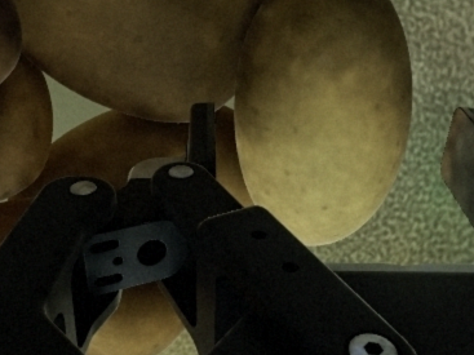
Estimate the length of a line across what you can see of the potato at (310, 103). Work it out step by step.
Actual size ≈ 5.0 cm
Edge pixels: (234, 103), (412, 103)
Size in the image = 412 − 234 = 178 px
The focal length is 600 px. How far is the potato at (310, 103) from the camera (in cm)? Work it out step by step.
Depth = focal length × actual size ÷ size in the image = 600 × 5.0 ÷ 178 = 16.9 cm
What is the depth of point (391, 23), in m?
0.16
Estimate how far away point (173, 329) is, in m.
0.17
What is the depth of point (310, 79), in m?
0.16
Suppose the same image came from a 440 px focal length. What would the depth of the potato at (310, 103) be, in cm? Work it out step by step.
Depth = focal length × actual size ÷ size in the image = 440 × 5.0 ÷ 178 = 12.4 cm
